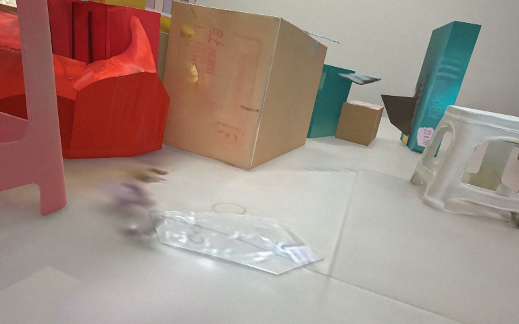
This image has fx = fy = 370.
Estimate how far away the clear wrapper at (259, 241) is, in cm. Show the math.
Actual span ≈ 31.2 cm
Edges: (150, 212), (321, 259)
Apparent span = √((321 - 150)² + (259 - 212)²) = 177 px
Distance from the camera = focal length × actual span / apparent span = 370 × 31.2 / 177 = 65.2 cm
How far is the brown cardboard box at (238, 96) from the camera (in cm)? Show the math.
Actual span ≈ 40.5 cm
Edges: (228, 163), (252, 12)
Apparent span = √((252 - 228)² + (163 - 12)²) = 153 px
Distance from the camera = focal length × actual span / apparent span = 370 × 40.5 / 153 = 97.9 cm
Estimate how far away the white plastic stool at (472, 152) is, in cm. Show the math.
Actual span ≈ 24.6 cm
Edges: (464, 200), (480, 110)
Apparent span = √((480 - 464)² + (200 - 110)²) = 91 px
Distance from the camera = focal length × actual span / apparent span = 370 × 24.6 / 91 = 100.0 cm
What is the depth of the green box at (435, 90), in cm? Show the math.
Actual span ≈ 63.7 cm
Edges: (414, 152), (459, 21)
Apparent span = √((459 - 414)² + (152 - 21)²) = 139 px
Distance from the camera = focal length × actual span / apparent span = 370 × 63.7 / 139 = 169.6 cm
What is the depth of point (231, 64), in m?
0.98
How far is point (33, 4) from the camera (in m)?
0.49
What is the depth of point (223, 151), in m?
1.03
